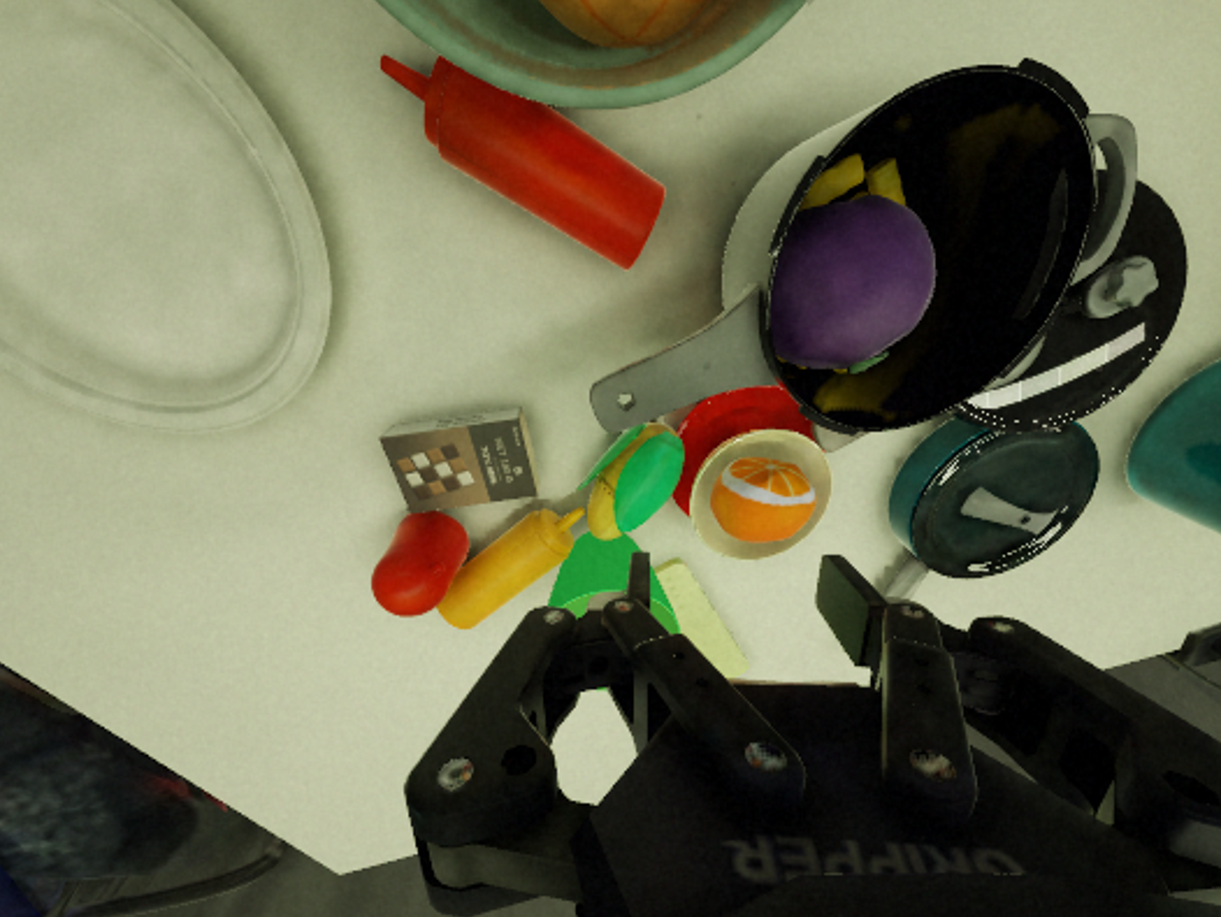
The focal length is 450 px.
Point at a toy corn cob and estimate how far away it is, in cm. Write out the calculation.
Position in the image: (613, 502)
Edge pixels: (587, 525), (677, 435)
Size in pixels = √((677 - 587)² + (525 - 435)²) = 127 px
Physical size ≈ 7.4 cm
Distance = focal length × physical size / size in pixels = 450 × 7.4 / 127 = 26.2 cm
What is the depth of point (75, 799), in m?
0.547
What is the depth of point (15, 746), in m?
0.490
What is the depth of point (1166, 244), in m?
0.213
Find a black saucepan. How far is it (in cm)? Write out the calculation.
Position in the image: (996, 203)
Edge pixels: (757, 184), (995, 380)
Size in pixels = √((995 - 757)² + (380 - 184)²) = 308 px
Physical size ≈ 12.6 cm
Distance = focal length × physical size / size in pixels = 450 × 12.6 / 308 = 18.4 cm
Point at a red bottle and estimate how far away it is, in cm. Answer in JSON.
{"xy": [511, 135], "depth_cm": 16.6}
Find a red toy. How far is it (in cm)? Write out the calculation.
Position in the image: (444, 549)
Edge pixels: (392, 613), (446, 515)
Size in pixels = √((446 - 392)² + (613 - 515)²) = 112 px
Physical size ≈ 6.4 cm
Distance = focal length × physical size / size in pixels = 450 × 6.4 / 112 = 25.7 cm
